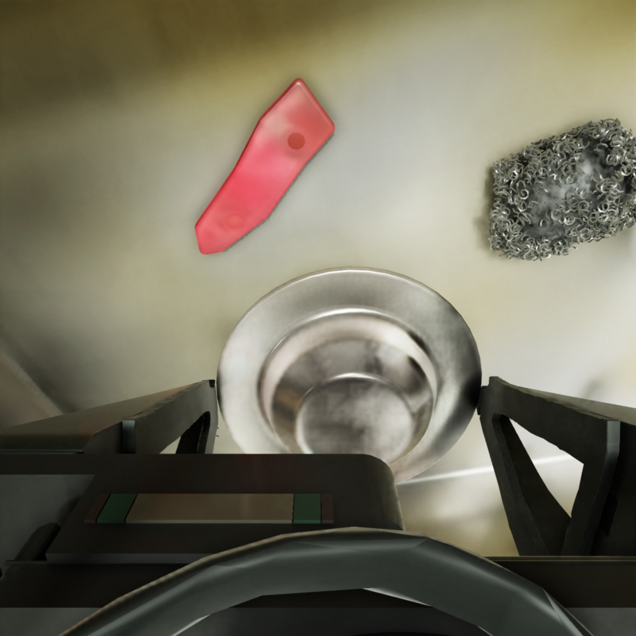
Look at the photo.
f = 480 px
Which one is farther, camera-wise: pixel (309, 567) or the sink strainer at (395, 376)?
The sink strainer at (395, 376).
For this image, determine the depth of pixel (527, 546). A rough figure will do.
12 centimeters.
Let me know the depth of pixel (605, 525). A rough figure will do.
Around 10 centimeters.
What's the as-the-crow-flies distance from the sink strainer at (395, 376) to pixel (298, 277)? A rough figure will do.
4 centimeters
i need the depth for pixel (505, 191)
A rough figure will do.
I'd say 22 centimeters.
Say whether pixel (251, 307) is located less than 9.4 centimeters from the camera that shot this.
no
